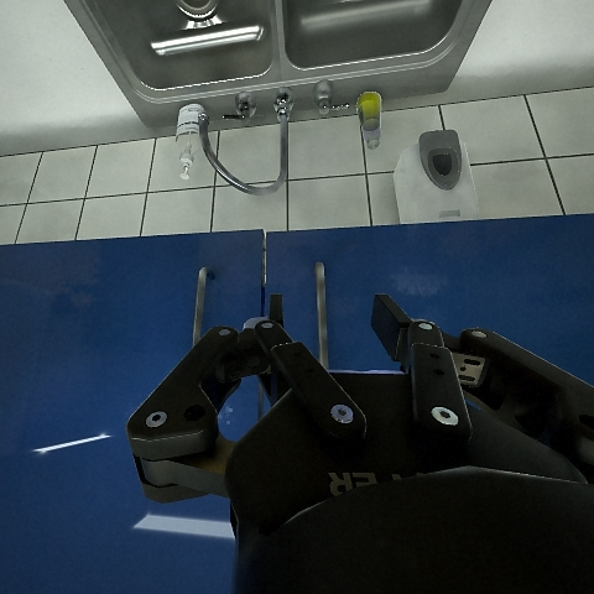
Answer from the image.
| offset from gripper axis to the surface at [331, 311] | Right 2 cm, down 4 cm. |
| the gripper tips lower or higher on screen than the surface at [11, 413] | Higher. |
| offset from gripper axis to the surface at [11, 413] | Left 29 cm, down 14 cm. |
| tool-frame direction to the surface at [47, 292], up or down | Down. |
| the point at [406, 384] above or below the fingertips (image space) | Below. |
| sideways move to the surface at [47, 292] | Left 28 cm. |
